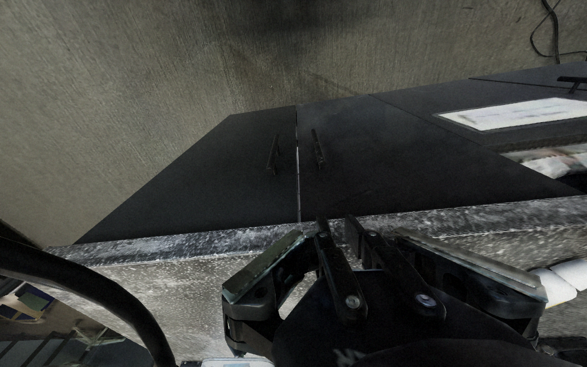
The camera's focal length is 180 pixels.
Distance from the claw tips to pixel [112, 317] is estimated at 14 in.
Comparing distances from the fingertips to pixel [303, 182] and to pixel [91, 253], the shorter one belongs to pixel [303, 182].
